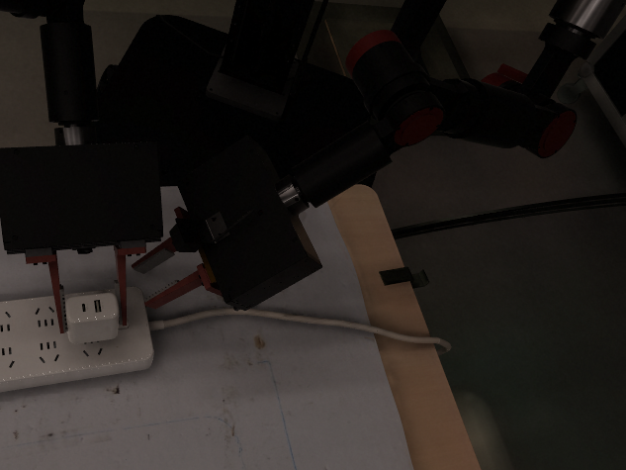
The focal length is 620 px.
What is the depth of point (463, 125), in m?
0.603
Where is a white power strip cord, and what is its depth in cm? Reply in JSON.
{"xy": [184, 318], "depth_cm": 68.0}
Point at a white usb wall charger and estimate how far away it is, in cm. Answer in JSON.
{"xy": [90, 321], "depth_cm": 56.8}
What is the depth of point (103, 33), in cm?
180.9
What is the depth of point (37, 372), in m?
0.604
